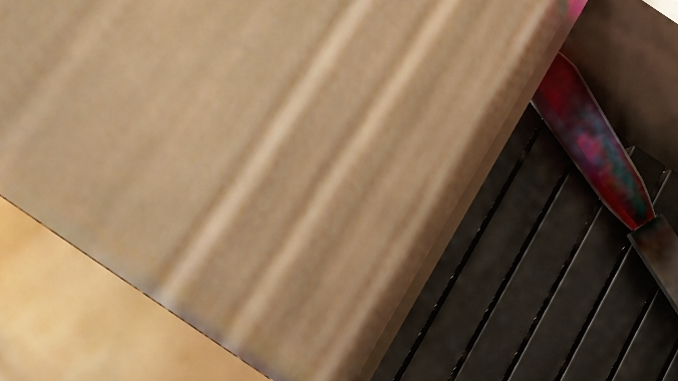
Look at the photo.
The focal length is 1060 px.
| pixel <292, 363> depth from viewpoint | 22.9 cm |
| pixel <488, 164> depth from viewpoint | 25.9 cm |
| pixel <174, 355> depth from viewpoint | 31.9 cm |
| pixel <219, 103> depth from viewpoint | 21.4 cm |
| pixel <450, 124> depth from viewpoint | 25.2 cm |
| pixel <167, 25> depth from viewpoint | 20.6 cm |
